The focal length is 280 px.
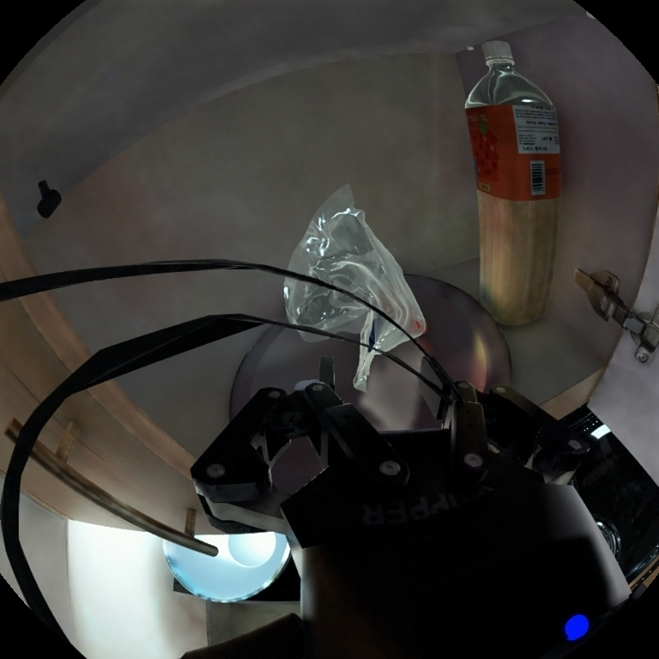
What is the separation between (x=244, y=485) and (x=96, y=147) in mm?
348

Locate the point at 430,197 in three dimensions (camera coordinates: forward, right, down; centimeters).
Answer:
(35.5, 14.4, -18.8)

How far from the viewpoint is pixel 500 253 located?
0.241 metres

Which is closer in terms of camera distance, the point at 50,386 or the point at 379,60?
the point at 50,386

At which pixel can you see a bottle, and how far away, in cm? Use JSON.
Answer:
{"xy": [519, 244], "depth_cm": 21.8}

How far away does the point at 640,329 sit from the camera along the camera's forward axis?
13.9 centimetres

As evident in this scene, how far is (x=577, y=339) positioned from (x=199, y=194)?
0.495m

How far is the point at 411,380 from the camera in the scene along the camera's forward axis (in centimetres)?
25.5

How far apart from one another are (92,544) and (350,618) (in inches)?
25.63

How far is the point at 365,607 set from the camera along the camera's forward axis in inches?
1.03

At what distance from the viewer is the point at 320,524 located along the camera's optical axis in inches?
2.29

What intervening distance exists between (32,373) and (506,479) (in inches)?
8.46

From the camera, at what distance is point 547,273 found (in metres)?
0.234

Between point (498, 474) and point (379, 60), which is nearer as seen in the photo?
point (498, 474)

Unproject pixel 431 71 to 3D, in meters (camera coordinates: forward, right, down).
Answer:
(0.245, 0.134, -0.341)

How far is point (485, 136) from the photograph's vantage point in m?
0.183

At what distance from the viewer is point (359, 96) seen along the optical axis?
26.6cm

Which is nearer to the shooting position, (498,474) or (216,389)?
(498,474)
